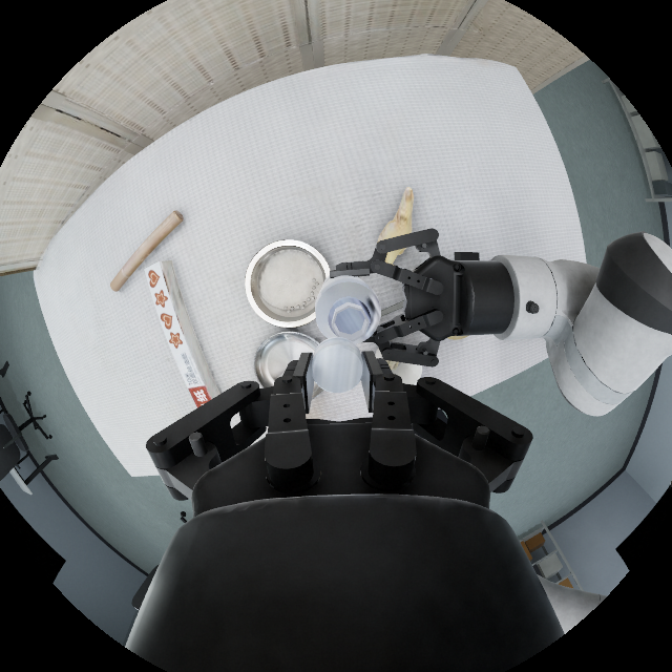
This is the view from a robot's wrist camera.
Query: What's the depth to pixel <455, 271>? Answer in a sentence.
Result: Pixel <455, 271> has a depth from the camera of 8.6 inches.
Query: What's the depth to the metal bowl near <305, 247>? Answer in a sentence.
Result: The metal bowl near <305, 247> has a depth from the camera of 14.5 inches.
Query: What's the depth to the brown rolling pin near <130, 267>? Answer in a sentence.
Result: The brown rolling pin near <130, 267> has a depth from the camera of 15.0 inches.
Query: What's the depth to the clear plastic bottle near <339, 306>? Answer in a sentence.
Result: The clear plastic bottle near <339, 306> has a depth from the camera of 7.3 inches.
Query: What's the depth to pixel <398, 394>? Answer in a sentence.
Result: Pixel <398, 394> has a depth from the camera of 3.6 inches.
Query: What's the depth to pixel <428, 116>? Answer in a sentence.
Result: Pixel <428, 116> has a depth from the camera of 12.9 inches.
